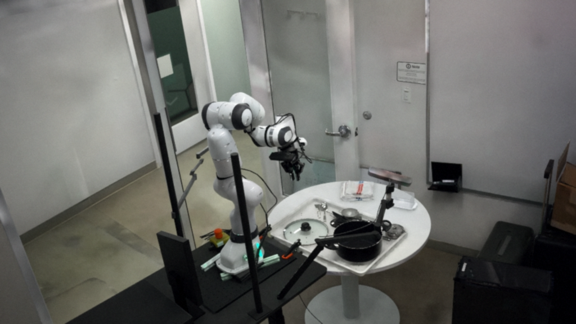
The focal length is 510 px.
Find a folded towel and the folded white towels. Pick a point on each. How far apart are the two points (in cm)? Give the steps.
Folded towel: at (349, 188), depth ≈ 306.5 cm
Folded white towels: at (354, 199), depth ≈ 303.2 cm
Offset in the image plane ≈ 7.2 cm
Depth offset = 306.5 − 303.2 = 3.3 cm
Total distance = √(offset in the image plane² + depth offset²) = √(7.2² + 3.3²) = 7.9 cm
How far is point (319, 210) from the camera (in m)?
2.96
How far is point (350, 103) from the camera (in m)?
3.21
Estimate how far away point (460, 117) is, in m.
3.16
